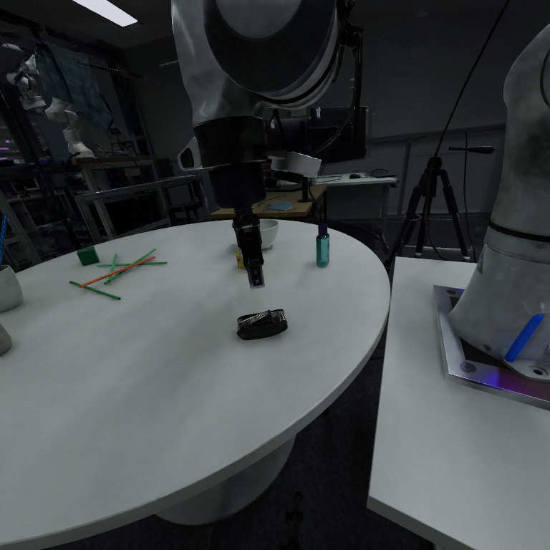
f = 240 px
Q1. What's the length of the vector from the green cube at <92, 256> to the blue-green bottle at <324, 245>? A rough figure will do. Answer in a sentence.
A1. The vector from the green cube at <92, 256> to the blue-green bottle at <324, 245> has a length of 79 cm.

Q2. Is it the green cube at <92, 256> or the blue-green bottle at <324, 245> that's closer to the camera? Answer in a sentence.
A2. Comparing the green cube at <92, 256> and the blue-green bottle at <324, 245>, the smaller distance from the camera belongs to the blue-green bottle.

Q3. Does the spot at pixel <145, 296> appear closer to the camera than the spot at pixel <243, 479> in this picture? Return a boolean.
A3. True

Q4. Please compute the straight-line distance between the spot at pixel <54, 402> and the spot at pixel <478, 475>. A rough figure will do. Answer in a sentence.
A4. Going straight from the spot at pixel <54, 402> to the spot at pixel <478, 475> covers 52 cm.

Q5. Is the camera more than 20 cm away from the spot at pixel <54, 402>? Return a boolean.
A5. True

